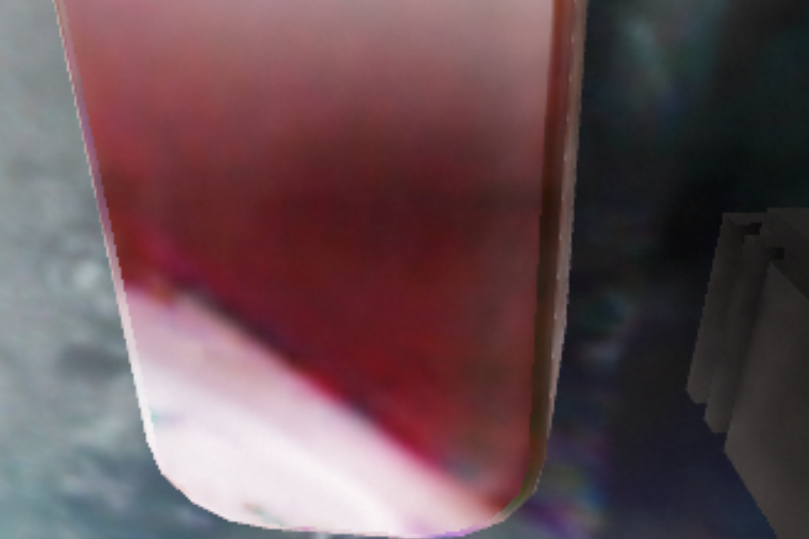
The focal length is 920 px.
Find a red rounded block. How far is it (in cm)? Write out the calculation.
Position in the image: (337, 330)
Opposite edges: (89, 166), (576, 166)
Size in pixels = 576 − 89 = 487 px
Real size ≈ 4.6 cm
Distance = focal length × real size / size in pixels = 920 × 4.6 / 487 = 8.7 cm
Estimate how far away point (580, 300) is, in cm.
12.3
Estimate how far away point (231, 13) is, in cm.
7.9
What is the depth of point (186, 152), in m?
0.086
